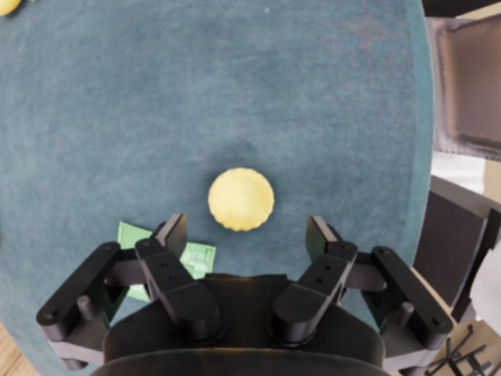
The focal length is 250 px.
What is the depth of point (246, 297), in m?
0.077
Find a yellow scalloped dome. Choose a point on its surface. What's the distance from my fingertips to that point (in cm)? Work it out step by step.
Where the fingertips would meet: at (246, 227), depth: about 15.6 cm
Yellow scalloped dome: at (231, 201), depth: about 19.5 cm
Forward = object depth - fingertip depth = 19.5 - 15.6 = 3.9 cm
Right of the fingertips: about -1.0 cm
Down from the fingertips: about -1.8 cm
Straight-line distance = sqrt(forward^2 + right^2 + down^2) = sqrt(3.9^2 + (-1.0)^2 + (-1.8)^2) = 4.4 cm
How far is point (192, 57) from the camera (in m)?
0.163
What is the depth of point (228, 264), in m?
0.220
